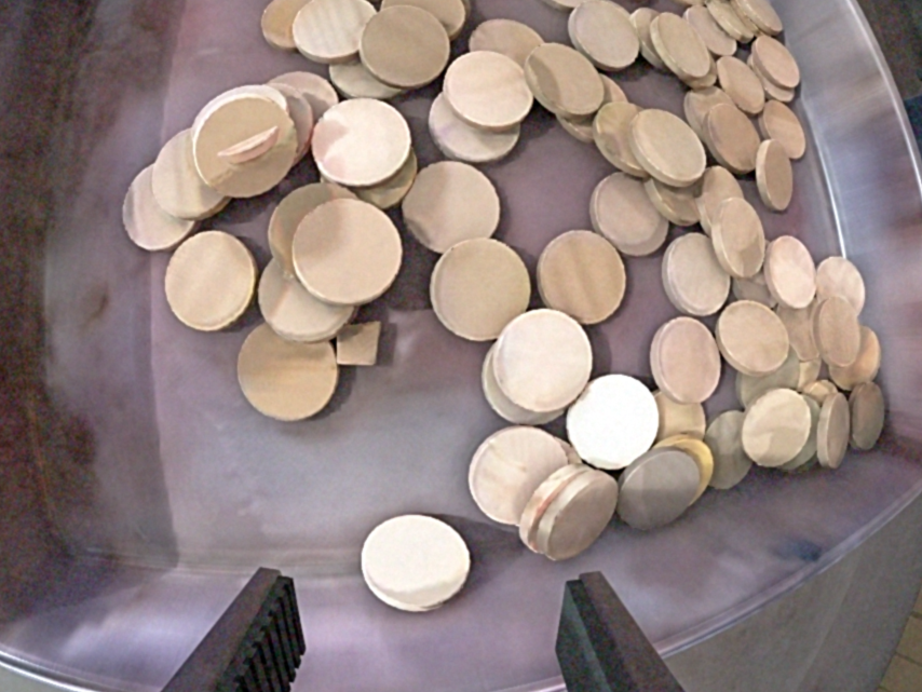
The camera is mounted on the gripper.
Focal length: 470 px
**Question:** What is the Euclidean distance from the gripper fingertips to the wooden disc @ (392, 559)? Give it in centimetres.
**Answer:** 5.8

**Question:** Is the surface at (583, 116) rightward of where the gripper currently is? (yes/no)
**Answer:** Yes.

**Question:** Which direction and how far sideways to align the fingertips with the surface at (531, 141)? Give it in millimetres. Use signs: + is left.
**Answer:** -37

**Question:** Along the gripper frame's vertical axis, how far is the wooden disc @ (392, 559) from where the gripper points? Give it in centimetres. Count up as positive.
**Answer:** -2.2

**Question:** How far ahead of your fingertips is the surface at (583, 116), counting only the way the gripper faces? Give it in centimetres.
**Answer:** 9.1

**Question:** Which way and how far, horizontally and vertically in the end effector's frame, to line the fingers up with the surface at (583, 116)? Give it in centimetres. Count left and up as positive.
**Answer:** [-5.7, 13.1]

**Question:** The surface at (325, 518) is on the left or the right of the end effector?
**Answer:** left

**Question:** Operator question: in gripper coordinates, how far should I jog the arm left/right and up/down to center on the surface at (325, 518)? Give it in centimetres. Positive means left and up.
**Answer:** [3.8, -1.6]

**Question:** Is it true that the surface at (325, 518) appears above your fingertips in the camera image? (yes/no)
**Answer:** Yes.

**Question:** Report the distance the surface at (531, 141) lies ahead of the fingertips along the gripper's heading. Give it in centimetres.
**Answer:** 9.8

